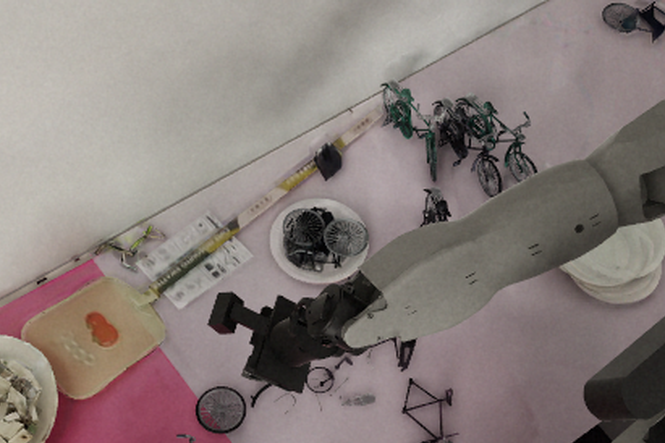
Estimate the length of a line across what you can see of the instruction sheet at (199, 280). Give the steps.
True size ≈ 13.7 cm
Opposite edges: (172, 302), (243, 245)
Size in the image = √((243 - 172)² + (302 - 245)²) = 91 px
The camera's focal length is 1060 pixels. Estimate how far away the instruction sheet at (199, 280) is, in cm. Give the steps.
Distance = focal length · true size / size in the image = 1060 · 13.7 / 91 = 159.6 cm
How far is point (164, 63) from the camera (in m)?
1.331
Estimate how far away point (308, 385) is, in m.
1.485
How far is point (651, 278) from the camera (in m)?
1.585
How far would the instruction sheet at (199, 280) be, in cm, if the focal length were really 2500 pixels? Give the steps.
Distance = focal length · true size / size in the image = 2500 · 13.7 / 91 = 376.4 cm
